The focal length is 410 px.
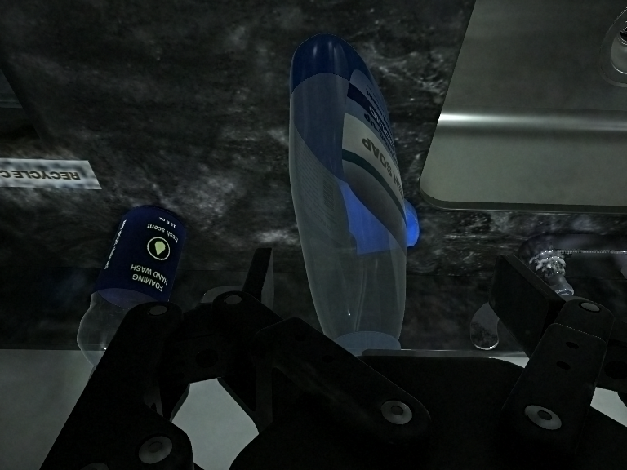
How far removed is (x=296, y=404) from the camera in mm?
83

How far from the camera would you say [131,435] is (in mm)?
71

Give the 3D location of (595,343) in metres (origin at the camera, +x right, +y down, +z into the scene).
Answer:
(0.063, 0.024, 0.092)

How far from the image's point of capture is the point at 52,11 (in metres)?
0.28

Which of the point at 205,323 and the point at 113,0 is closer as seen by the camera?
the point at 205,323

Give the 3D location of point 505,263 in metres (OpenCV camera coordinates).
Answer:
(0.070, 0.011, 0.150)

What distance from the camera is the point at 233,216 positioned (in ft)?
1.43

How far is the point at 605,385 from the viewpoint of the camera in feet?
0.37

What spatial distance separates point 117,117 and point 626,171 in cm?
54.3

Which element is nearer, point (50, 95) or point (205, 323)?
point (205, 323)

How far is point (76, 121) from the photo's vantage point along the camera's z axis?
34.8 centimetres

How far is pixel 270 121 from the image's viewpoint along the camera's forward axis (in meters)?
0.35

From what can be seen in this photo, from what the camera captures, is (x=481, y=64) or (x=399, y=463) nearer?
(x=399, y=463)

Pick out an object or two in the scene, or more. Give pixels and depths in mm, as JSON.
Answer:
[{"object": "clear bottle", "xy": [368, 307], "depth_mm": 176}, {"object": "faucet handle", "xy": [479, 332], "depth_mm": 441}]

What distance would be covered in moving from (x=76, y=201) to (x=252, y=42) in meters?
0.25

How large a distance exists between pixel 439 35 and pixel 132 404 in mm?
303

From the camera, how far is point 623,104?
0.50 meters

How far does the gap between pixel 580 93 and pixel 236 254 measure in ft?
1.48
